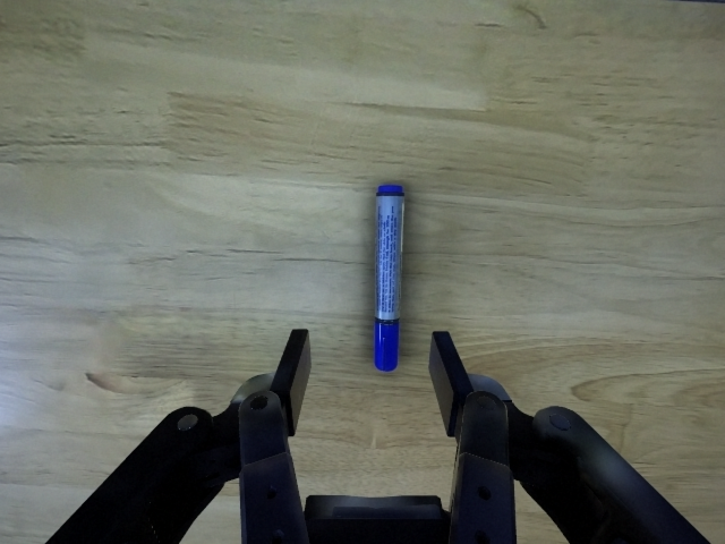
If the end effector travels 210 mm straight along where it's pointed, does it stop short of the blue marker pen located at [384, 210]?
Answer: no
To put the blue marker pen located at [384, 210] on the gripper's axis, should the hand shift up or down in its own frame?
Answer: up
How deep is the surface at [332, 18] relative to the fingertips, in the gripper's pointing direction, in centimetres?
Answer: around 13.2 cm
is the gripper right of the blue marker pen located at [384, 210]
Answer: no
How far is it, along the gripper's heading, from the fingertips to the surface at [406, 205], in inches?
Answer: around 4.0 in
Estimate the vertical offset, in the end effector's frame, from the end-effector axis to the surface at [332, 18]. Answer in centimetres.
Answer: 15.0 cm up
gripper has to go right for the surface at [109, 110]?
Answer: no
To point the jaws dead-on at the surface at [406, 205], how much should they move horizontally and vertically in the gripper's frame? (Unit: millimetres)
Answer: 27 mm to the right / 38 mm up
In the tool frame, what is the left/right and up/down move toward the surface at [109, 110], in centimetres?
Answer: 17.1 cm to the left / 9.8 cm up
